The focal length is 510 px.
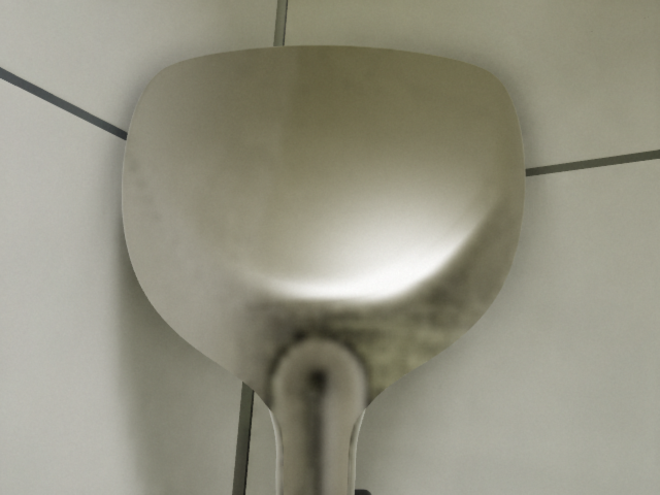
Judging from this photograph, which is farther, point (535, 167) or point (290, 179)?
point (535, 167)

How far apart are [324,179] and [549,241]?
6.8 centimetres

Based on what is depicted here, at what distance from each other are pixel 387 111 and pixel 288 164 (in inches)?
1.20

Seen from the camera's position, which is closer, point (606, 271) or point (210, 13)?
point (606, 271)

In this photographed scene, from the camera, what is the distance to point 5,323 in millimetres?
107

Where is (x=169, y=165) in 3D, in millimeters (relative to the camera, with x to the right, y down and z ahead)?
(-36, -18, 114)

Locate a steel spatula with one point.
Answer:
[239, 200]

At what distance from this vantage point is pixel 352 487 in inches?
3.58

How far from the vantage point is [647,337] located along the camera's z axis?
0.121 m

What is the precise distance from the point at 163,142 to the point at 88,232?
3.0 centimetres

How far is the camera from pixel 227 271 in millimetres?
96

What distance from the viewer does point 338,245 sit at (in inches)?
3.91

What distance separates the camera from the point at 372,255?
0.322 feet

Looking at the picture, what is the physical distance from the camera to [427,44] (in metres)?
0.172

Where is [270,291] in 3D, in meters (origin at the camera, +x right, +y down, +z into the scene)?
(-0.011, 0.008, 0.094)

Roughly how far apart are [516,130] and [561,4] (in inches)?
2.22

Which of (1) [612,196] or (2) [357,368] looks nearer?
(2) [357,368]

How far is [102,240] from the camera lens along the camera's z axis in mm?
128
